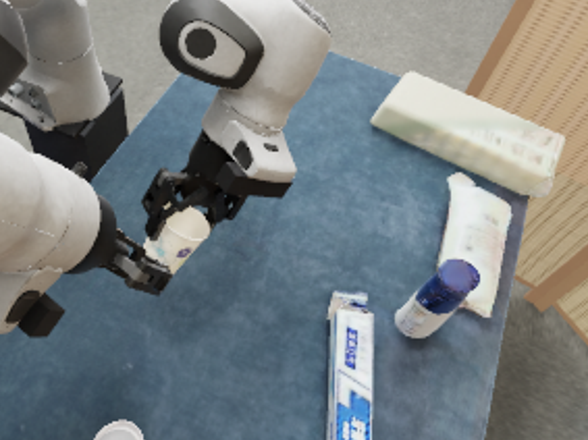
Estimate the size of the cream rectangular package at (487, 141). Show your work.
Actual size: about 31.4 cm
Opposite edges: (386, 98), (554, 170)
Size in the image = sqrt((554 - 386)^2 + (170 - 98)^2) = 183 px
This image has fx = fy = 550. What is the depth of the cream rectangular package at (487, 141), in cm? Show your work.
Distance = focal length * actual size / size in the image = 550 * 31.4 / 183 = 94.4 cm
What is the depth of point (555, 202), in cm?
144.1
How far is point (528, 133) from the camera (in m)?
1.014
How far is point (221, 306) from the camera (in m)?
0.838
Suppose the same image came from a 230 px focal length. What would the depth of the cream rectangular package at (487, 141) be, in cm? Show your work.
Distance = focal length * actual size / size in the image = 230 * 31.4 / 183 = 39.5 cm
